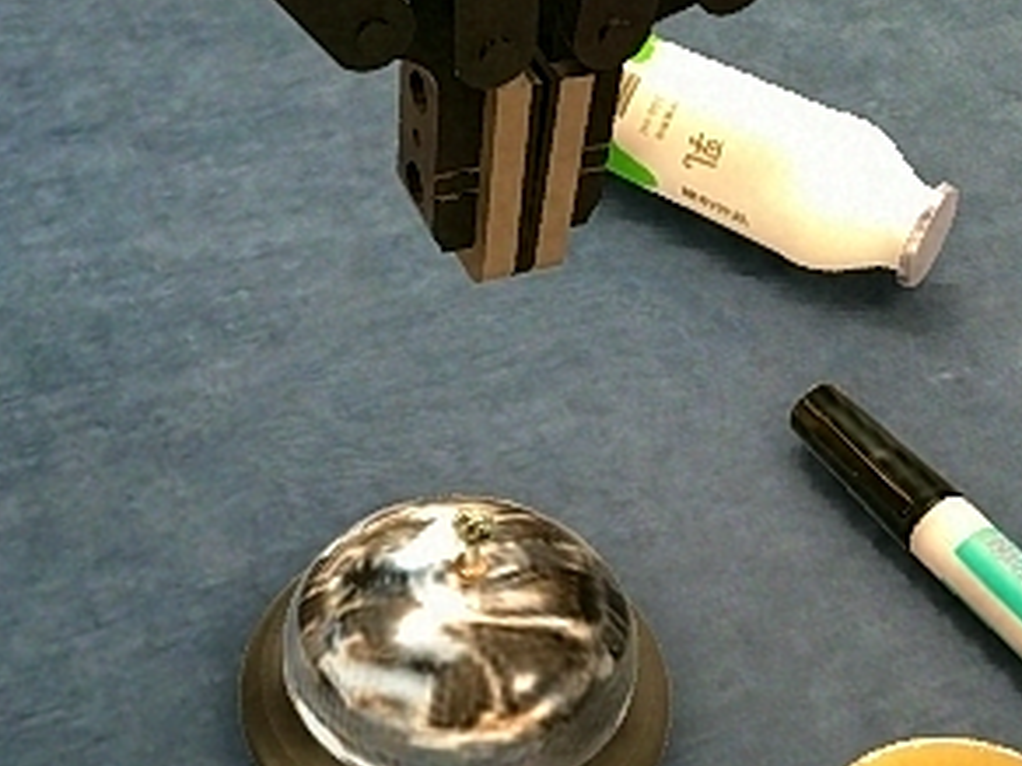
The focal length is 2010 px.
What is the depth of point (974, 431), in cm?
47.3
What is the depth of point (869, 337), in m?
0.491
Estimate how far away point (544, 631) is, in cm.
36.3
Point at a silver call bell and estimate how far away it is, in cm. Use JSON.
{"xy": [432, 704], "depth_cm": 35.4}
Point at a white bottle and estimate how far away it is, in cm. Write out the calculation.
Location: (722, 120)
Endpoints: (732, 230), (793, 95)
Size in the image = sqrt((793 - 732)^2 + (230 - 95)^2) = 148 px
True size ≈ 3.6 cm
Distance from the camera = focal length * true size / size in the image = 2010 * 3.6 / 148 = 48.9 cm
